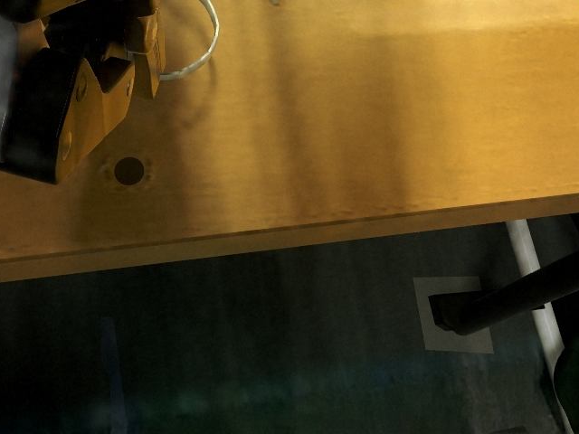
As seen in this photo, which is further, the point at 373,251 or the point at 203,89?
the point at 373,251

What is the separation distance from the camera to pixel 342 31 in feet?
0.92

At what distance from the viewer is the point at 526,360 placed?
1.18 meters

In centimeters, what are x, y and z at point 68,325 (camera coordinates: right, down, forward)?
(-29.6, 14.6, 106.9)

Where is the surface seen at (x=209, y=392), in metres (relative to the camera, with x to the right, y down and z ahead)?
(-0.108, 0.237, 1.078)

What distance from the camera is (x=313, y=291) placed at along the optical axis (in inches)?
45.28

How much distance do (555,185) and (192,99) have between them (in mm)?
129

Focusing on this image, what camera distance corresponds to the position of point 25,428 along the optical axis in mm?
1020

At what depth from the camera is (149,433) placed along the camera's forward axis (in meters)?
1.05

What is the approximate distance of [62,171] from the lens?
0.461 feet

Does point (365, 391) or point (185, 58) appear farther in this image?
point (365, 391)

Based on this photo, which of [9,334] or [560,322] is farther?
[560,322]

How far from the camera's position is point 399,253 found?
3.918ft

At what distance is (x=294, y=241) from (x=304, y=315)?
87.2 centimetres

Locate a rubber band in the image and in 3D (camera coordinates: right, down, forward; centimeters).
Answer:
(207, 4), at (-2.6, -6.7, 25.3)

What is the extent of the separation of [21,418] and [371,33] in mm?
889

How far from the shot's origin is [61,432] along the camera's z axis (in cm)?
102.6
